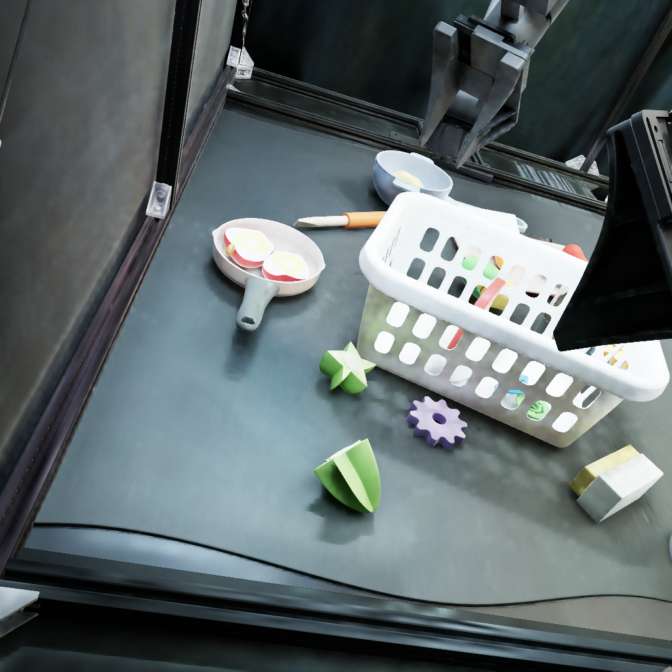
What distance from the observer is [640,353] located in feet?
1.697

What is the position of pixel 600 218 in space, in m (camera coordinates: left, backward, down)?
(-0.496, -1.094, -0.220)

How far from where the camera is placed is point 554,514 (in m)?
0.482

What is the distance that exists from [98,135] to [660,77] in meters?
1.218

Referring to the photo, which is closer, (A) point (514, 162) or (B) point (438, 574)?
(B) point (438, 574)

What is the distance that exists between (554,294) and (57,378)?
0.598 metres

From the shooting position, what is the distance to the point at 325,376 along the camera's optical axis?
53.0 cm

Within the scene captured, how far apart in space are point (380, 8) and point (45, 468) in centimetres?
102.9

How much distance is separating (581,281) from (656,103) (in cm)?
118.8

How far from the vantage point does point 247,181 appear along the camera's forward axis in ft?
2.573

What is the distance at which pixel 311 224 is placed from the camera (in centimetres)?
72.2

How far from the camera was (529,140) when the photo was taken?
1262 mm

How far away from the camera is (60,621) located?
317 millimetres

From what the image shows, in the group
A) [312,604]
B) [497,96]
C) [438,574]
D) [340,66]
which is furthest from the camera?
[340,66]

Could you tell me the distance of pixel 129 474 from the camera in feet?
1.299

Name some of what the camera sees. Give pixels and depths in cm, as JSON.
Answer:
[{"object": "white plastic basket", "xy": [389, 330], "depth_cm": 52.0}, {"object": "purple toy gear", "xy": [447, 434], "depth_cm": 50.3}, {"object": "white block", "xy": [632, 483], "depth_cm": 48.2}]

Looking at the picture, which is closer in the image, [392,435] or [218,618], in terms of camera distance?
[218,618]

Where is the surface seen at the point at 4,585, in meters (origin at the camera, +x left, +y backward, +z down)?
(0.173, -0.304, 0.130)
